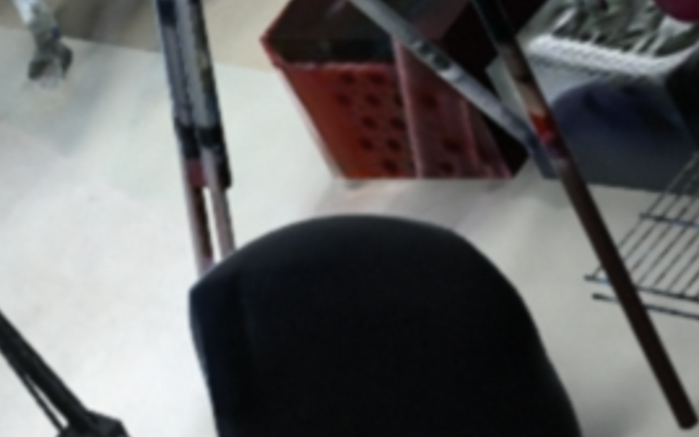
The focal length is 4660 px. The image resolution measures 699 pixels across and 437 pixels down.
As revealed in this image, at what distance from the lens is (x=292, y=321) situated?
5150mm

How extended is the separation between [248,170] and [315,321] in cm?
90.1

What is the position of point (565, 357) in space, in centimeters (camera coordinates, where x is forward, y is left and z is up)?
(543.3, -25.1, -16.2)

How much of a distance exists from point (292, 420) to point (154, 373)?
60.2 cm

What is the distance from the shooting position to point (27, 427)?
18.907ft

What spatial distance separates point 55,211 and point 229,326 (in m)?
0.967

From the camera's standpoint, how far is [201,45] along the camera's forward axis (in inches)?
204.89

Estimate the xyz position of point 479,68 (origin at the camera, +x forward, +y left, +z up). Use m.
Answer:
(5.683, -0.158, 0.182)

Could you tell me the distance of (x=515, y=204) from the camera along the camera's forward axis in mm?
5714

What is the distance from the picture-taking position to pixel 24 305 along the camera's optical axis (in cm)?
597.9

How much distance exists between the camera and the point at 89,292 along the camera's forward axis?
5.942 metres

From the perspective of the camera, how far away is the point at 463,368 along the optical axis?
5.078 metres

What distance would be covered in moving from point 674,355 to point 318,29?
697 millimetres

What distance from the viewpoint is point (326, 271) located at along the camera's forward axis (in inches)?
202.25

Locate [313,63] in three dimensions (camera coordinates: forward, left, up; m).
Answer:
(5.781, 0.045, 0.192)

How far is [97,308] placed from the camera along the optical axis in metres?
5.907

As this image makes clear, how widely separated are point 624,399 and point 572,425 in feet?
0.469

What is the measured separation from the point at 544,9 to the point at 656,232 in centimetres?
32.5
